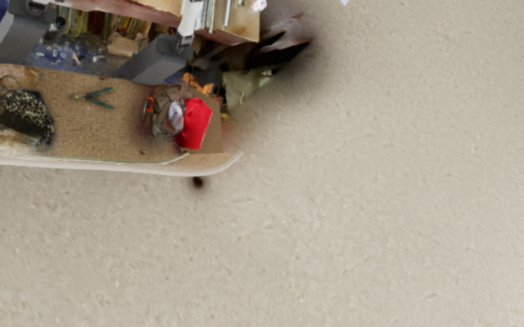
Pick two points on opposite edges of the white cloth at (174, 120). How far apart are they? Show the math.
Actual span ≈ 15.4 cm
Endpoints: (170, 132), (180, 107)
Span in pixels = √((180 - 170)² + (132 - 107)²) = 27 px
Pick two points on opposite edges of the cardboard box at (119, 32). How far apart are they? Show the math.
Actual span ≈ 26.3 cm
Endpoints: (105, 29), (146, 38)
Span in pixels = √((146 - 105)² + (38 - 29)²) = 42 px
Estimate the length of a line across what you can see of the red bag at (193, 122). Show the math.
Actual span ≈ 14.2 cm
Endpoints: (183, 120), (207, 127)
Span in pixels = √((207 - 183)² + (127 - 120)²) = 25 px
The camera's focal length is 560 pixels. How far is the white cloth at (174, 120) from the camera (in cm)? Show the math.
Depth = focal length × actual span / span in pixels = 560 × 15.4 / 27 = 319.4 cm
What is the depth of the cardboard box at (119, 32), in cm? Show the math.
Depth = focal length × actual span / span in pixels = 560 × 26.3 / 42 = 350.7 cm
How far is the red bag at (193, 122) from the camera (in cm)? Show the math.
Depth = focal length × actual span / span in pixels = 560 × 14.2 / 25 = 318.1 cm
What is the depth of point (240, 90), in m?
3.929
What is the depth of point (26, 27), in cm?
247.0
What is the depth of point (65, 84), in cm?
291.4
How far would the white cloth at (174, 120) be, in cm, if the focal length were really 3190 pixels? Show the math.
Depth = focal length × actual span / span in pixels = 3190 × 15.4 / 27 = 1819.5 cm
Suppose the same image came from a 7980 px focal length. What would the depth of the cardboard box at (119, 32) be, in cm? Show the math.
Depth = focal length × actual span / span in pixels = 7980 × 26.3 / 42 = 4997.0 cm
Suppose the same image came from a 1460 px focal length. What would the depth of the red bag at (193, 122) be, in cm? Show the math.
Depth = focal length × actual span / span in pixels = 1460 × 14.2 / 25 = 829.3 cm
